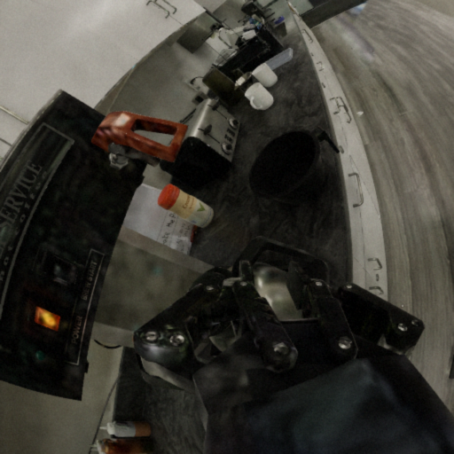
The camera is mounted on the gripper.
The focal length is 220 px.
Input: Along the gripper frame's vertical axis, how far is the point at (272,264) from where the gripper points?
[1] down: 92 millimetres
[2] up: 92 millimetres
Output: 1
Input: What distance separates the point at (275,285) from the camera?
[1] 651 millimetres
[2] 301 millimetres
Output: 2
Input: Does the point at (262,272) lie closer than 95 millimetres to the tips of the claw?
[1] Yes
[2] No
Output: 2
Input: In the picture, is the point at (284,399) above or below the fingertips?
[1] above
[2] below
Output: 2
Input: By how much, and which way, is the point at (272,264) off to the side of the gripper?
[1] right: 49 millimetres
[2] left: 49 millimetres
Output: 1
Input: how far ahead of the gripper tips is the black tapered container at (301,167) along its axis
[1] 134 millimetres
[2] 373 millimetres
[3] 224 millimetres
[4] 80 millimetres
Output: 2
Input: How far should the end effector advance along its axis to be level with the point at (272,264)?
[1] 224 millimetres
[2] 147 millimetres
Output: 1
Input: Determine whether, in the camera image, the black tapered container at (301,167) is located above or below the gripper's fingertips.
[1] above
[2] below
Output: 1
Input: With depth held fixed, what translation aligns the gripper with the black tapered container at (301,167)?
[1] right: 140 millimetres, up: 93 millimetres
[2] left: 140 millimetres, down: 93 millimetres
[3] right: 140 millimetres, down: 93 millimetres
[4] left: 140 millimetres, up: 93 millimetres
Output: 1
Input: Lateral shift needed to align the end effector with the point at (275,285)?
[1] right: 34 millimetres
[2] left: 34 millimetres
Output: 1
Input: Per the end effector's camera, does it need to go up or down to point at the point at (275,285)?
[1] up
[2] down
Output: 2
